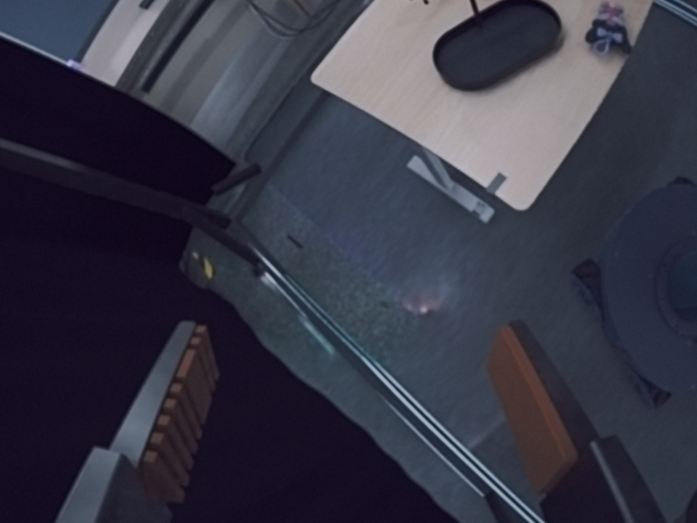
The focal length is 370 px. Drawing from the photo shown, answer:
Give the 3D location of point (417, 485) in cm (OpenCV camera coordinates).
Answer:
(25.5, 80.1, 114.8)

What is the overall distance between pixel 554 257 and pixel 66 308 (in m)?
1.536

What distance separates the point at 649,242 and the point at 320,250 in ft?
3.840

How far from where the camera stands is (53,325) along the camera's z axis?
2.463 feet

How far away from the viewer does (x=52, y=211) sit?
111.8 cm

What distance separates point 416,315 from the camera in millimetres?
1289

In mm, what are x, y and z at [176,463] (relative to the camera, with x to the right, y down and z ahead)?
(-31, 38, 56)

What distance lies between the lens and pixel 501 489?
102.6 centimetres

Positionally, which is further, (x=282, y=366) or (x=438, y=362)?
(x=282, y=366)

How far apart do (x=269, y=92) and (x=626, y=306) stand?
1794 mm

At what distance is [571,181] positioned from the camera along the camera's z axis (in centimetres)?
109.9

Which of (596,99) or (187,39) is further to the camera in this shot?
(187,39)

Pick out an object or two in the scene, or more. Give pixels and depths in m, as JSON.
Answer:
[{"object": "black oval tray", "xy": [478, 50], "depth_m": 0.652}]

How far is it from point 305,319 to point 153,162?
3.037 ft

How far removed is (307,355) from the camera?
145.9 centimetres

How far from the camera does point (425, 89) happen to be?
69.8cm

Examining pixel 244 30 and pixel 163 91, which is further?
pixel 244 30

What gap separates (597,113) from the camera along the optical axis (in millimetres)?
1067
